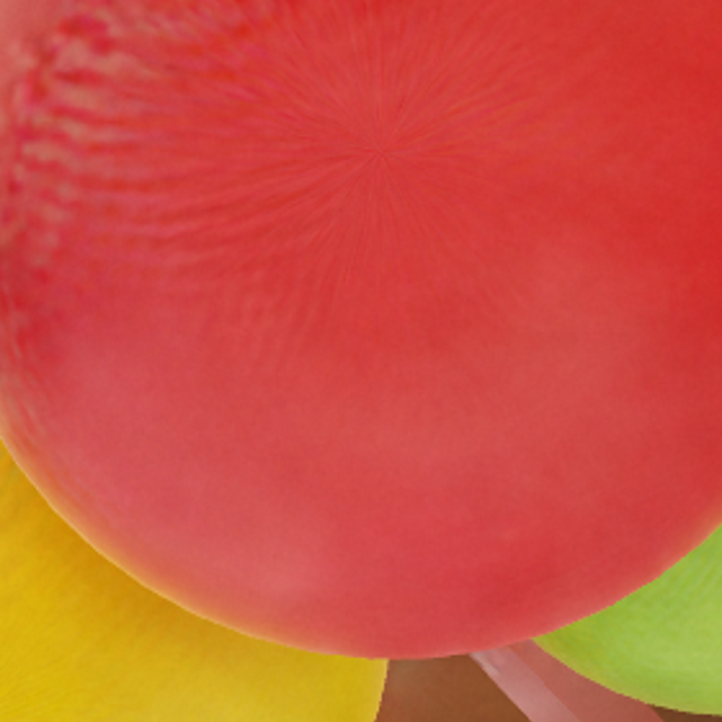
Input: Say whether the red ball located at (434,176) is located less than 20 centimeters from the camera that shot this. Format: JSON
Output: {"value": true}
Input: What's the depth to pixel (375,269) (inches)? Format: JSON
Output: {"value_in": 3.2}
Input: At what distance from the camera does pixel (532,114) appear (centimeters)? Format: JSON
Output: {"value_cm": 8.2}
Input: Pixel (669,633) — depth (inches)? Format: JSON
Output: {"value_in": 5.7}
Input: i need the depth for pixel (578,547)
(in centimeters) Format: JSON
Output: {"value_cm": 9.4}
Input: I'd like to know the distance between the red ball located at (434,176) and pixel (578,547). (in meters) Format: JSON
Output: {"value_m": 0.027}
